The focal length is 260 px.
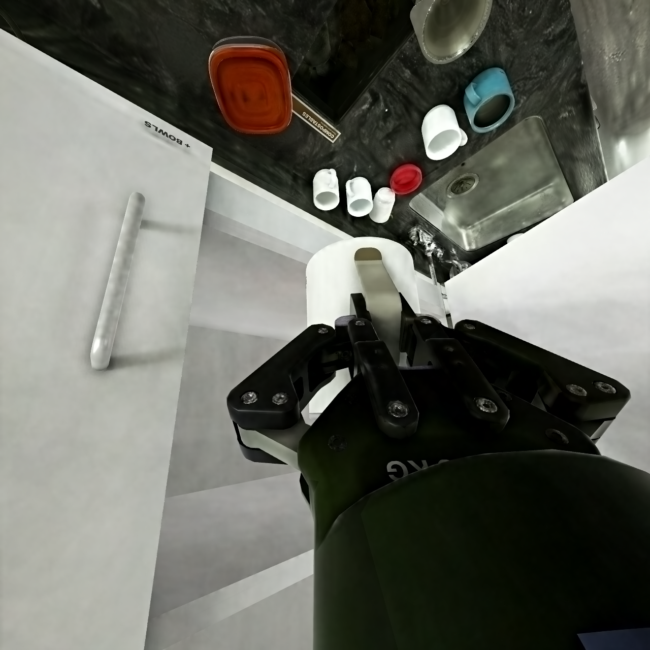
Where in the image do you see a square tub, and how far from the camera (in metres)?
[262, 43], 0.477 metres

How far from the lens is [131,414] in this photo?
0.15 m

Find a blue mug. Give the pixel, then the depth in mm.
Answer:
(485, 91), 547 mm

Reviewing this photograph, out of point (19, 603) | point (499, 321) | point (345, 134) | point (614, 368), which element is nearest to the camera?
point (19, 603)

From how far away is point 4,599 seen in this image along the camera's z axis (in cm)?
10.9

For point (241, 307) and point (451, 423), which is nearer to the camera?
point (451, 423)

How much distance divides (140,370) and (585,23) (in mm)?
2056

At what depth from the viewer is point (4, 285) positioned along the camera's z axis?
0.13 meters

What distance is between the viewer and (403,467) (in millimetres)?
65

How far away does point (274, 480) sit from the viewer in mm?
482

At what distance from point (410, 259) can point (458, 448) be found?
166 millimetres

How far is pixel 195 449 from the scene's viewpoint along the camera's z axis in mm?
443

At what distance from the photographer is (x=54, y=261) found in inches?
5.79

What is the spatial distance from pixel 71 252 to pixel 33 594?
166mm

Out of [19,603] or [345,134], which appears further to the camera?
[345,134]

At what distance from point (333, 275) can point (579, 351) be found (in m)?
0.31

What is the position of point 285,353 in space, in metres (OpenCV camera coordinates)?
(-0.016, 0.011, 0.106)

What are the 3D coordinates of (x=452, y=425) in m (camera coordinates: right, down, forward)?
(0.037, 0.030, 0.077)

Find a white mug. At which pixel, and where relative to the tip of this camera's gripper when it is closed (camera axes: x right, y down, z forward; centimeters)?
(363, 189), offset (8.3, -39.4, 61.5)

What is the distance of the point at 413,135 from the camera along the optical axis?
2.276 feet
